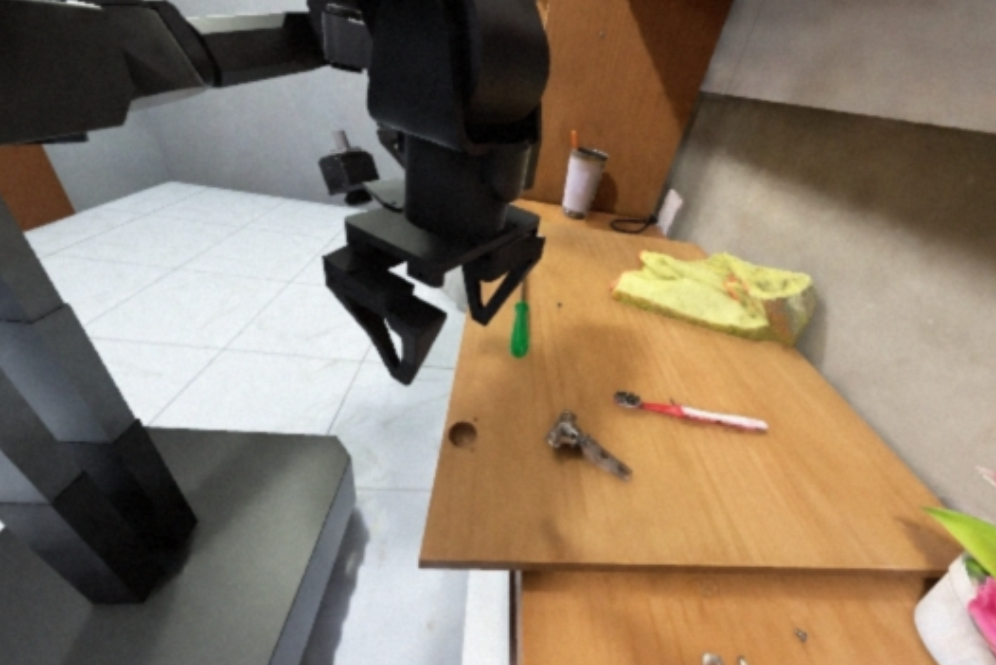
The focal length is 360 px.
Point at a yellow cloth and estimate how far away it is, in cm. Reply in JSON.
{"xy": [699, 287], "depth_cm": 58.1}
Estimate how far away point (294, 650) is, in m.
0.753
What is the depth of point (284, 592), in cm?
73.0
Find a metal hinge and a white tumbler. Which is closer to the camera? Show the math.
Metal hinge: at (565, 429), depth ≈ 36.0 cm
White tumbler: at (591, 161), depth ≈ 86.7 cm
Compare the depths: 36.0 < 86.7
Closer to the camera: metal hinge
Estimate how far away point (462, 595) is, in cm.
97.3
